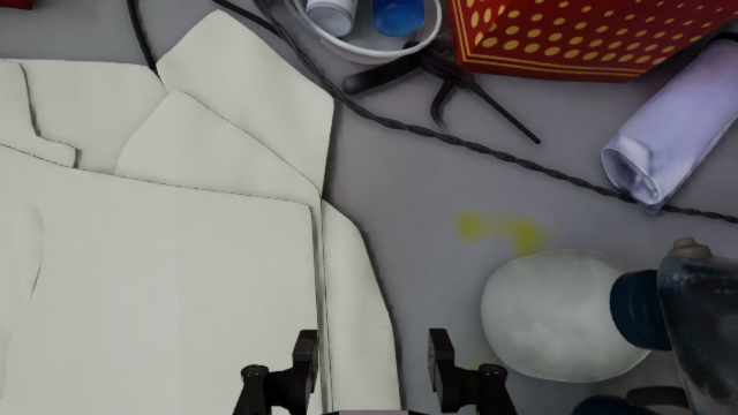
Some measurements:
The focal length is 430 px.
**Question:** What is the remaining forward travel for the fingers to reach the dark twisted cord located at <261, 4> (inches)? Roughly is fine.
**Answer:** 8

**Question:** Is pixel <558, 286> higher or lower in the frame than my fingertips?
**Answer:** higher

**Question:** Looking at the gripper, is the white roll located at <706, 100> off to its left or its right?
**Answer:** right

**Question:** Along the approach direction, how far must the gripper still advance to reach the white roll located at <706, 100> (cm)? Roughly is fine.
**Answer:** 25

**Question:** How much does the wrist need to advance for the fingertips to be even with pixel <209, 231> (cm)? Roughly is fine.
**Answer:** 11

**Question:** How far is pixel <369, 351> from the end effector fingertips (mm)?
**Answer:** 118

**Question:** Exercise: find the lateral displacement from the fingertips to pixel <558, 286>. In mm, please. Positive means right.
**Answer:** +114

